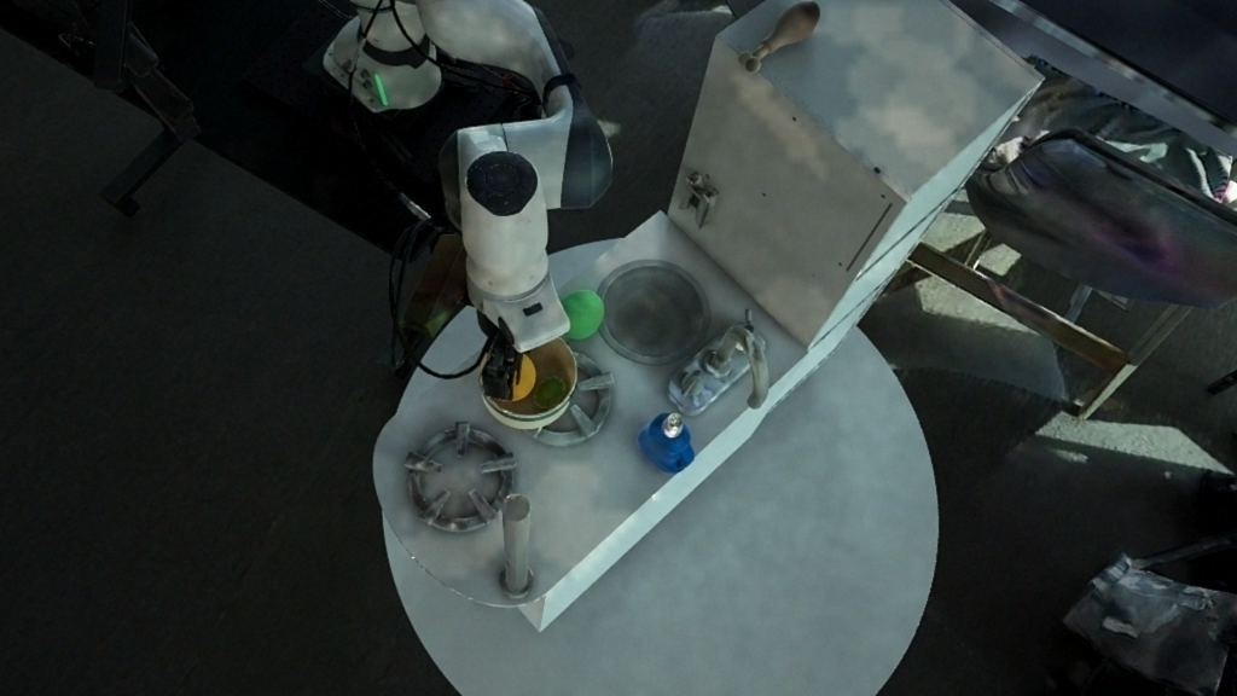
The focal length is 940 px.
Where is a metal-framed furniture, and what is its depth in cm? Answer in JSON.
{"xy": [1166, 204], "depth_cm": 179.9}
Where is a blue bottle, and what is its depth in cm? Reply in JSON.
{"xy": [650, 447], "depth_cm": 118.2}
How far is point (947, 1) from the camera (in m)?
1.096
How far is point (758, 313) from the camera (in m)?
1.335
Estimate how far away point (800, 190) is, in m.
1.102
